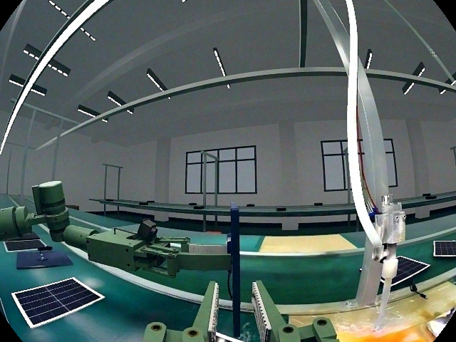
**I need the offset from my fingertips to the grey metal fixture at pixel (387, 220) along my own left/right, up/down and forward/back axes. Answer in inches.**
Right: 8.9 inches, then up: 1.7 inches, then forward: 1.8 inches.

**How far into the scene is the surface at (347, 284), counting from the camera, in inches?**
14.2 inches.

**How far to the side of the end effector does the solar panel at pixel (74, 296) lie, in inches?**
Left: 14.0 inches.

**Looking through the gripper camera, what's the vertical distance between the gripper's aim line and the thin dark panel at pixel (236, 271), in inches?**
Up: 0.6 inches.

**Distance of the thin dark panel at pixel (236, 271) from the lens, in inches?**
6.2 inches.

**right shift needed to reach the surface at (353, 117)?**
Yes.

